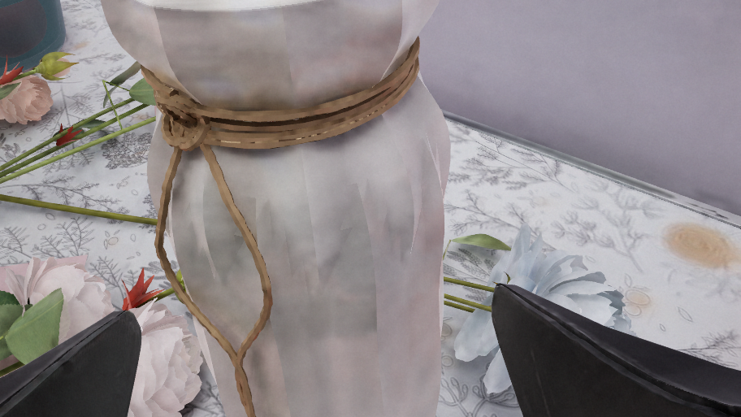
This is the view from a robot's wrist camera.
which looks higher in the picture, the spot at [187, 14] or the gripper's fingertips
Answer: In the picture, the spot at [187, 14] appears higher than the gripper's fingertips.
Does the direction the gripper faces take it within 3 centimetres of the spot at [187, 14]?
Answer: no
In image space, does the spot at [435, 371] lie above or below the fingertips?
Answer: In the image, the spot at [435, 371] is below the fingertips.
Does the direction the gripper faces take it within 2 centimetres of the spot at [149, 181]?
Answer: no
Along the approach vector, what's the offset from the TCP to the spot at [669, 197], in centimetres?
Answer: Approx. 18.6 centimetres.
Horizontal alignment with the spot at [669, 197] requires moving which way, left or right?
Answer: Right, no doubt.
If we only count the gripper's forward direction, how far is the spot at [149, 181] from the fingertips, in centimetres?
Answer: 1.7 centimetres more.
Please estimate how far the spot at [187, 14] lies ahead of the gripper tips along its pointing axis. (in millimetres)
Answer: Around 7 millimetres forward.
